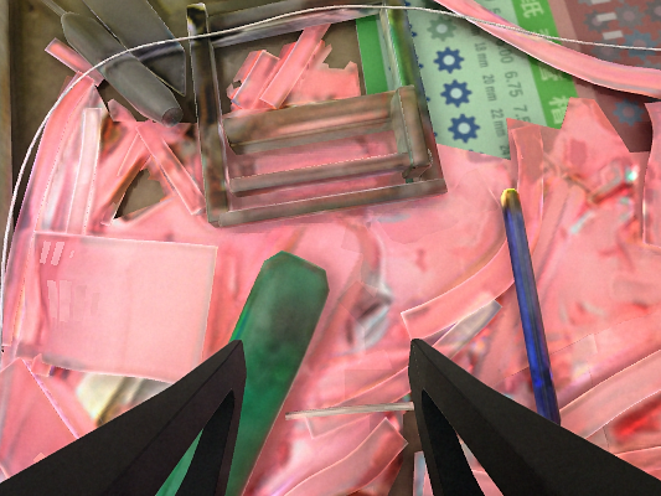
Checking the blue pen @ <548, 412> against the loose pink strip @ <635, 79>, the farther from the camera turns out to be the loose pink strip.
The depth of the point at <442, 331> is seventeen centimetres.
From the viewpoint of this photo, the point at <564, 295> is eighteen centimetres away.
